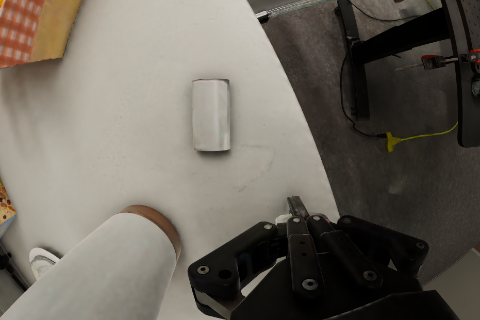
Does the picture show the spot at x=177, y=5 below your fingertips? No
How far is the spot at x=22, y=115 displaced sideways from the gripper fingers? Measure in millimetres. Left by 312 millimetres
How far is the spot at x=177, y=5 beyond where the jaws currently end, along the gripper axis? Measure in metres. Approximately 0.009 metres
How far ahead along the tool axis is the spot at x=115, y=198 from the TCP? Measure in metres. Approximately 0.011 metres
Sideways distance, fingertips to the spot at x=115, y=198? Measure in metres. Left by 0.165 metres
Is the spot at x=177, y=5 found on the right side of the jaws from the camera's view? No
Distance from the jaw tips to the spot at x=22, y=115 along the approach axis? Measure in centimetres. Approximately 1.2 centimetres
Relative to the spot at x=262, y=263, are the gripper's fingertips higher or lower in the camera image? Higher
